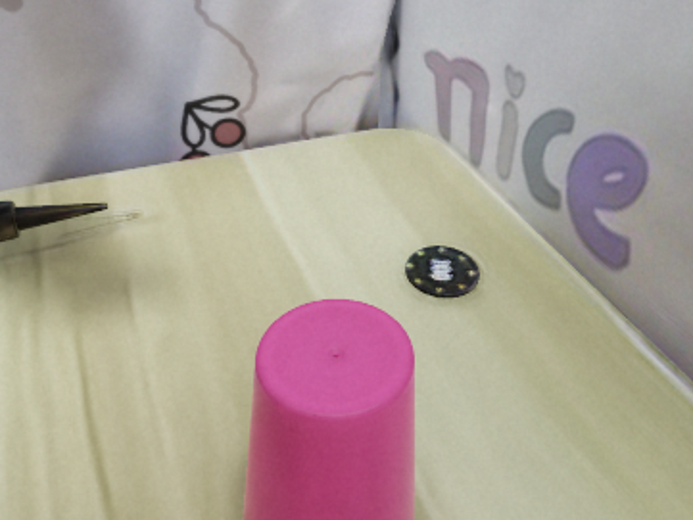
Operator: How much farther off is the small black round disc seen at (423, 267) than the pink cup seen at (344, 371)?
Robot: 6.2 inches
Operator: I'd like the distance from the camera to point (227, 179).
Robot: 15.7 inches
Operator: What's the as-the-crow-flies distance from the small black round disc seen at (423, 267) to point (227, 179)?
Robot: 5.5 inches
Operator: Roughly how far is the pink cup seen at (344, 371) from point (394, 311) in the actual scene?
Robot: 5.5 inches
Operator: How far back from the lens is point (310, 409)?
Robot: 6.6 inches
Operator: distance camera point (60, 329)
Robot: 11.9 inches
